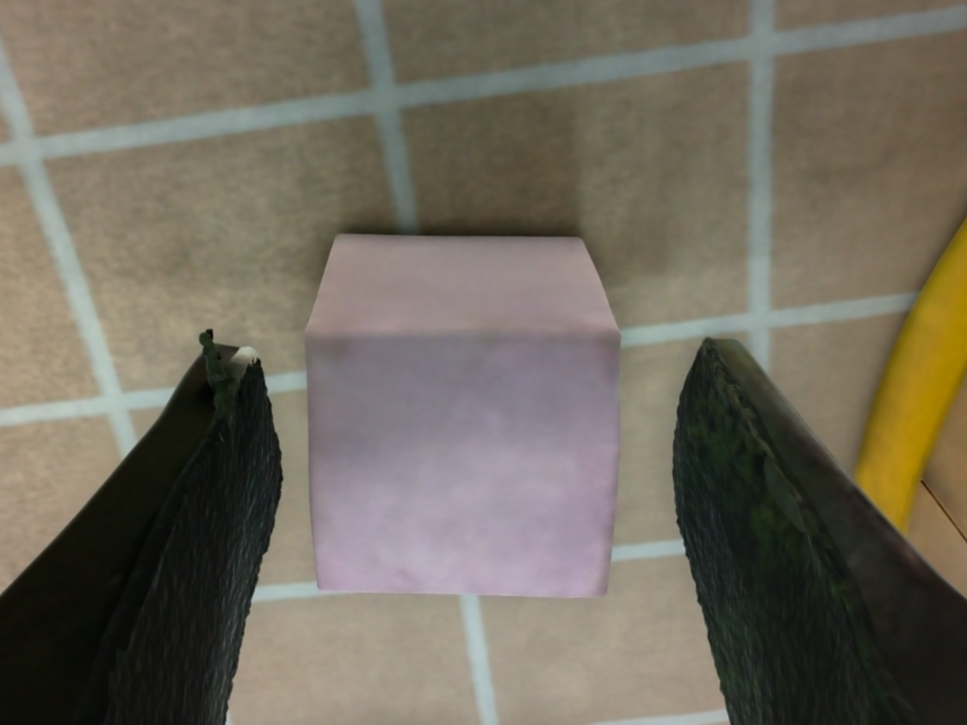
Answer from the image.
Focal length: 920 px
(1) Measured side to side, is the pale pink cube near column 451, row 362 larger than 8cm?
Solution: no
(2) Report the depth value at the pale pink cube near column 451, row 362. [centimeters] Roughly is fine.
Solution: approx. 10cm
